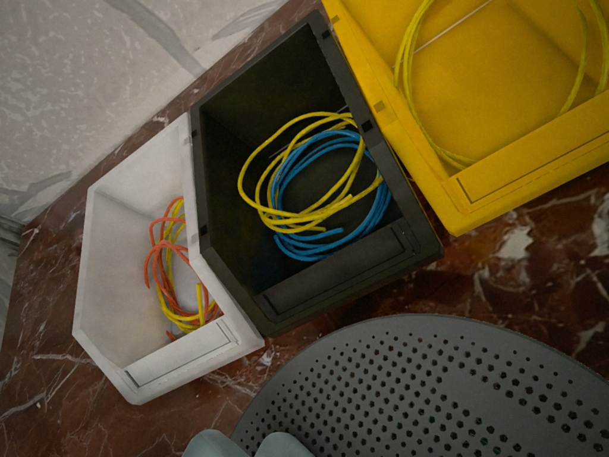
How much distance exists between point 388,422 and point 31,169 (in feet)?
2.031

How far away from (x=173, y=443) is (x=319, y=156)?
9.38 inches

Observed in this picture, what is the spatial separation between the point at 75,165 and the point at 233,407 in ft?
1.552

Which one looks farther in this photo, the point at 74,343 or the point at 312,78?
the point at 74,343

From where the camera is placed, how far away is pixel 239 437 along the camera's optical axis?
0.202m

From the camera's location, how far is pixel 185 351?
28.1 cm

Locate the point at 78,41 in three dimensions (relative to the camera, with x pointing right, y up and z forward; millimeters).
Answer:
(-257, 212, 491)

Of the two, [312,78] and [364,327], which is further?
[312,78]

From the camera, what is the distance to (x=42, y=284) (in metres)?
0.518

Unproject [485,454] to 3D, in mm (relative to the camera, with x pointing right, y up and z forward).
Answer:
(62, -77, 147)

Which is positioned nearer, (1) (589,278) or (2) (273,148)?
(1) (589,278)

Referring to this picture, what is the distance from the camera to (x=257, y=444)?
0.197 metres

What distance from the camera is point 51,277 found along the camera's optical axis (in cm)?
51.2

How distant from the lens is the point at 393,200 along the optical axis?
0.939 feet

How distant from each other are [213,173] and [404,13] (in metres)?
0.175

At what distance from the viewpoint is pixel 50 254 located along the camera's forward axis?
53.8 centimetres

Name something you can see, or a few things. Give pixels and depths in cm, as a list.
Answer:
- yellow cable (298, 218): 24.6 cm
- blue cable (381, 192): 27.6 cm

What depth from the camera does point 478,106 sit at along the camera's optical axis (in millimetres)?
279
